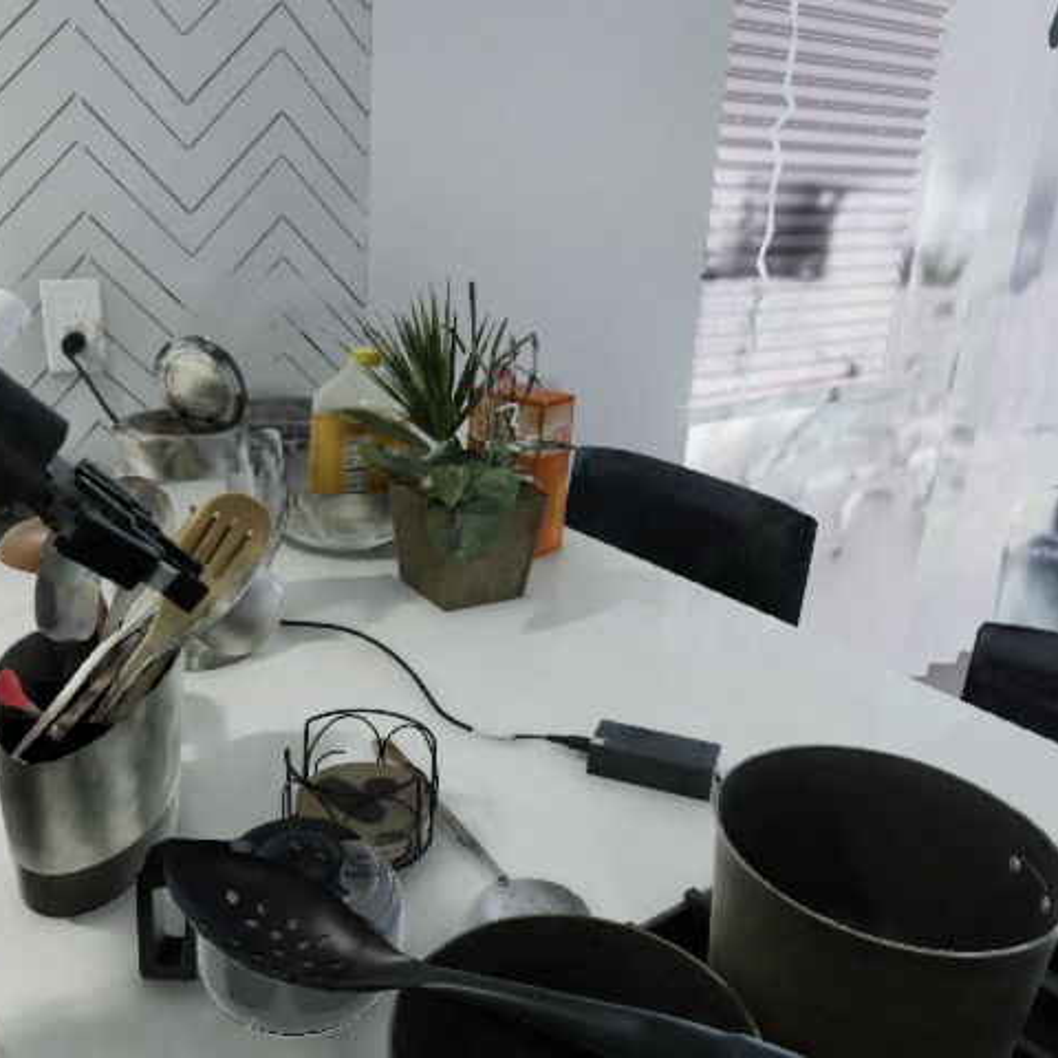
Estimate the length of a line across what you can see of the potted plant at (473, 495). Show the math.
Real span ≈ 33.5 cm
Edge pixels: (414, 331), (511, 599)
Span in the image = √((511 − 414)² + (599 − 331)²) = 285 px
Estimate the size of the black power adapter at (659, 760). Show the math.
Real span ≈ 10.9 cm
Edge pixels: (588, 744), (716, 773)
Span in the image = √((716 − 588)² + (773 − 744)²) = 131 px
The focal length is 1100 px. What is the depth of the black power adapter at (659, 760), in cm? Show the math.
Depth = focal length × real span ÷ span in the image = 1100 × 10.9 ÷ 131 = 91.5 cm
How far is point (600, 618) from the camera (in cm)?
128.0
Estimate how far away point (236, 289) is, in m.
1.666
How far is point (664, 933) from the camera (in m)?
0.757
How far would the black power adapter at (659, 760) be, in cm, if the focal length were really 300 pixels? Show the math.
Depth = focal length × real span ÷ span in the image = 300 × 10.9 ÷ 131 = 25.0 cm
